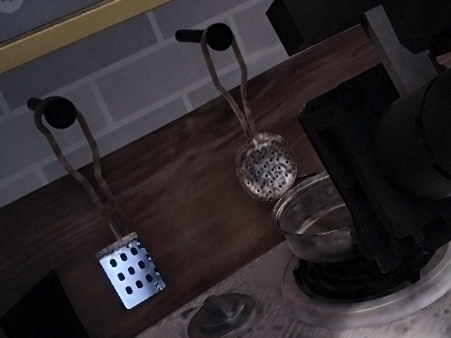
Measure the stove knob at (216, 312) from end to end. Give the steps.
Physical size: about 3.9 cm
Opposite edges: (195, 320), (247, 302)
Size in pixels = sqrt((247 - 195)^2 + (320 - 302)^2) = 55 px
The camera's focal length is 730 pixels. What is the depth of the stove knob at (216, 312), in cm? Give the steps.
Depth = focal length * physical size / size in pixels = 730 * 3.9 / 55 = 51.8 cm
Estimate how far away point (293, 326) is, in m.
0.488
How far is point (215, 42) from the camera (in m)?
0.467
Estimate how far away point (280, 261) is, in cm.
57.1
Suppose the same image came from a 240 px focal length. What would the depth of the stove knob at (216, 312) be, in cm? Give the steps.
Depth = focal length * physical size / size in pixels = 240 * 3.9 / 55 = 17.0 cm
